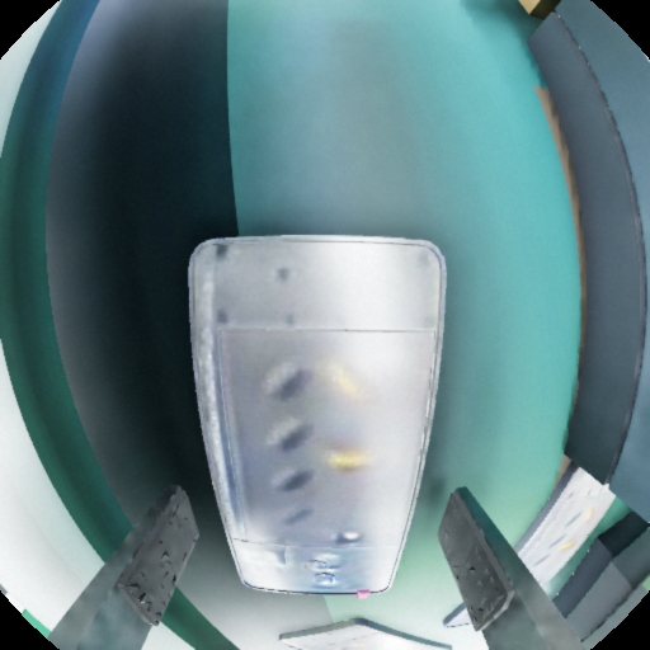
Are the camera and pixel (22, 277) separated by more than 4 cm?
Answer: yes
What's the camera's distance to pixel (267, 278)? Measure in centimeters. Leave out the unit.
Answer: 7.8
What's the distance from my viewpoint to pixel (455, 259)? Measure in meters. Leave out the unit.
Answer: 0.082
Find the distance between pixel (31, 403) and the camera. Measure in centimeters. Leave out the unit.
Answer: 6.9
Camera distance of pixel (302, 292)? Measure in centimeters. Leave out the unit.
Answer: 7.9
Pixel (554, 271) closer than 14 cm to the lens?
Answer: yes
